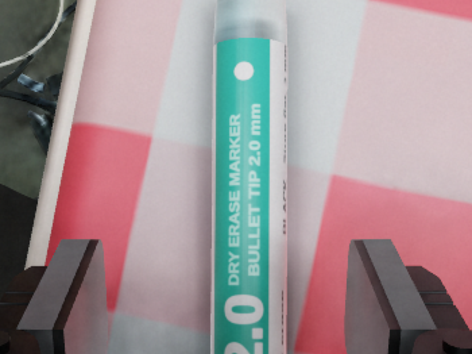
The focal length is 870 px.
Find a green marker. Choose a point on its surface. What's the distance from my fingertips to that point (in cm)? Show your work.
Where the fingertips would meet: at (225, 299), depth: about 15.5 cm
Green marker: at (233, 330), depth: about 18.3 cm
Forward = object depth - fingertip depth = 18.3 - 15.5 = 2.8 cm
Right of the fingertips: about 0.2 cm
Down from the fingertips: about 0.8 cm
Distance = sqrt(forward^2 + right^2 + down^2) = sqrt(2.8^2 + 0.2^2 + 0.8^2) = 2.9 cm
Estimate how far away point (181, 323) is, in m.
0.197
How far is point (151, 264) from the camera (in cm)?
19.8
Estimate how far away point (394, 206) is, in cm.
19.9
